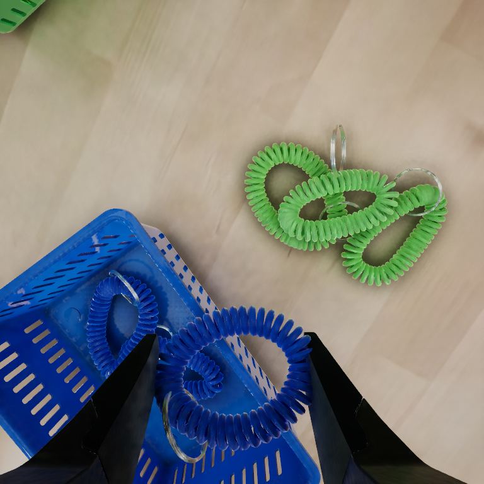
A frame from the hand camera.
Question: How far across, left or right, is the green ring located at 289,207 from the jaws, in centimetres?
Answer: right: 2.8 centimeters

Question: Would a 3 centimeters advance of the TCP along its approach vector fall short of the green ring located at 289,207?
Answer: yes

